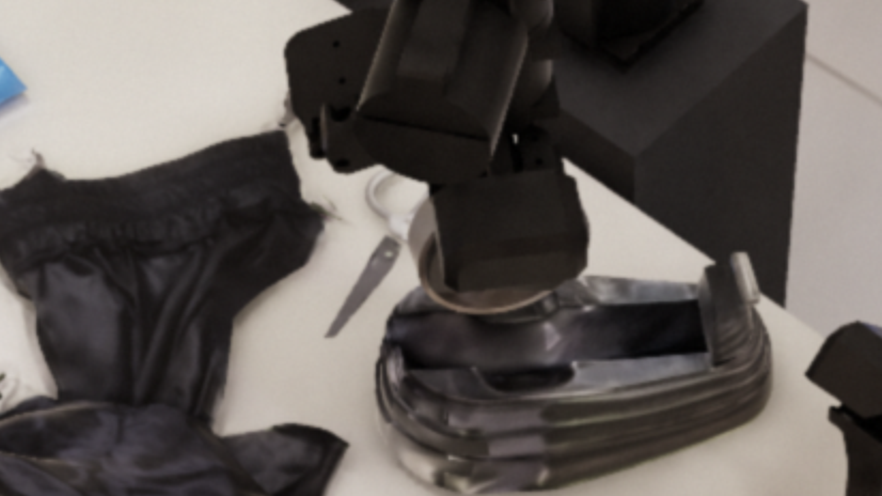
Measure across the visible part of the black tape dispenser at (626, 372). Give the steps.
True span: about 19.2 cm
Edges: (376, 398), (772, 358)
Span in the image = sqrt((772 - 376)^2 + (398 - 358)^2) = 398 px
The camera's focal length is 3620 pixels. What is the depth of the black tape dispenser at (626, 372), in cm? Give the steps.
Depth = focal length * true span / span in the image = 3620 * 19.2 / 398 = 174.6 cm
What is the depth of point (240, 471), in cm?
170.5
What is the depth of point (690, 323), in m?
1.76
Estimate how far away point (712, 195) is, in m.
1.96
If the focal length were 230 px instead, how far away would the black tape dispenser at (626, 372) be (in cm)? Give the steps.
Depth = focal length * true span / span in the image = 230 * 19.2 / 398 = 11.1 cm
